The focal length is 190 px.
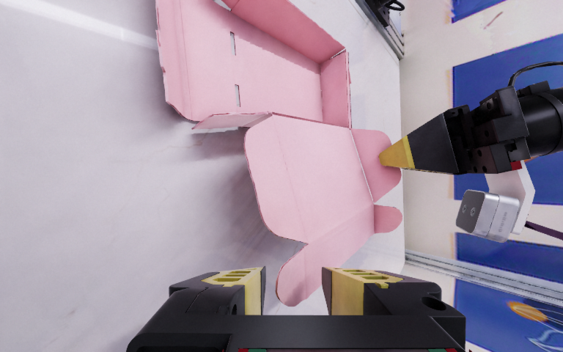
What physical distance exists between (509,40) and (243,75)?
76.4cm

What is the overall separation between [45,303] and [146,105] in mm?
117

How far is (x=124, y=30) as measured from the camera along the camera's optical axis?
0.115 meters

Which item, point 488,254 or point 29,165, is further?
point 488,254

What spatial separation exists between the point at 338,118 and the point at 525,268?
29.54 inches

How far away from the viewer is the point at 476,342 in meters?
0.409

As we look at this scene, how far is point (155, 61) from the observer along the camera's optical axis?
126mm

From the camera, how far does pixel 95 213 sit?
105 mm

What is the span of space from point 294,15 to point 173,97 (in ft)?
0.482

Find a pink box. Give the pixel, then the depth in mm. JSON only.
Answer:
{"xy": [322, 214], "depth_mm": 156}

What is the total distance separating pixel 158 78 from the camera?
128 mm

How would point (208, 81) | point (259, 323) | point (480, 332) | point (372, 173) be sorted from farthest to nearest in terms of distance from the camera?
point (480, 332)
point (372, 173)
point (208, 81)
point (259, 323)

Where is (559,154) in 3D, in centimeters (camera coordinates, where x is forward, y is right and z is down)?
(46.6, 69.4, -5.4)

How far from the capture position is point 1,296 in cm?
8.4

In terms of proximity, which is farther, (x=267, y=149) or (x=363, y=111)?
(x=363, y=111)

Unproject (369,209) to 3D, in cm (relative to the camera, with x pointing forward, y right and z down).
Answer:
(22.6, 10.6, 4.0)

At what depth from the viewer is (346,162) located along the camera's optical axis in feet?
0.702

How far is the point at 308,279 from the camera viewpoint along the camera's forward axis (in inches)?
5.46
